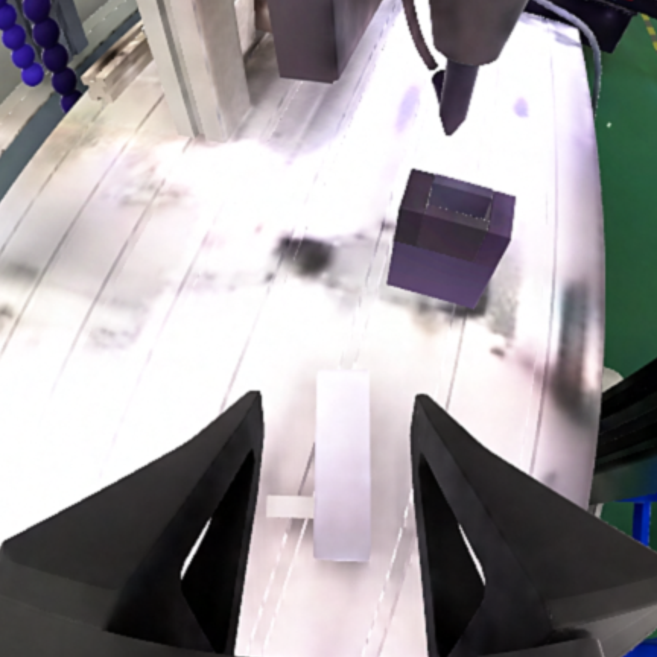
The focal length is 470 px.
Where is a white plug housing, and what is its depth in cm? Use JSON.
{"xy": [350, 508], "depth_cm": 11.1}
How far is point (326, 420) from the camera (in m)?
0.123
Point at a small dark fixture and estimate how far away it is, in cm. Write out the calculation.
Pixel: (457, 236)
Opposite edges: (397, 225), (503, 254)
Span in the image = sqrt((503 - 397)**2 + (254 - 225)**2) = 110 px
Physical span ~ 3.6 cm
Depth = focal length * physical span / span in the image = 470 * 3.6 / 110 = 15.4 cm
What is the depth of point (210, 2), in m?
0.165
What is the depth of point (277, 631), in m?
0.125
